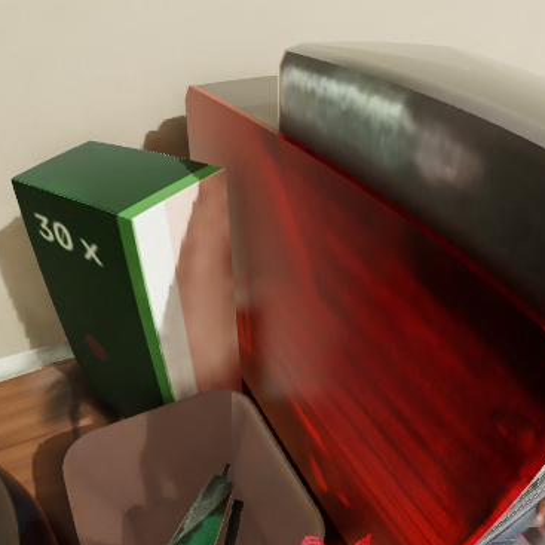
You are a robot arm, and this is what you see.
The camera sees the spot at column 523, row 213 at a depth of 0.082 metres.
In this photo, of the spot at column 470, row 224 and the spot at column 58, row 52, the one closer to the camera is the spot at column 470, row 224.
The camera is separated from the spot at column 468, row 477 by 0.107 metres.
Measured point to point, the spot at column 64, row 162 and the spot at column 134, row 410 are 0.150 metres apart.
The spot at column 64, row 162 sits 0.214 metres from the camera.
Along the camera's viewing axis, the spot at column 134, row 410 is 0.262 metres out.
